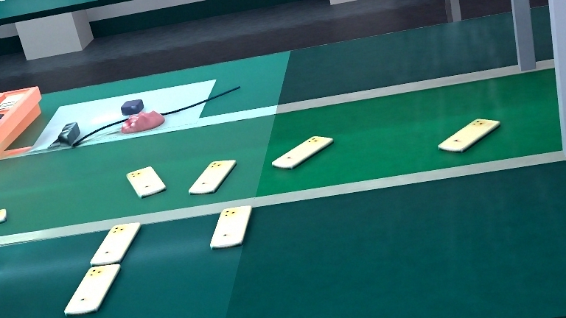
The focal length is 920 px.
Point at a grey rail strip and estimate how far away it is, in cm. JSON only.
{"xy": [30, 237], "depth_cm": 153.7}
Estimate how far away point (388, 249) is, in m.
1.25
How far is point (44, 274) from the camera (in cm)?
139.6
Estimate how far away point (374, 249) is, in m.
1.26
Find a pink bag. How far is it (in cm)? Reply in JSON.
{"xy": [150, 123], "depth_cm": 193.3}
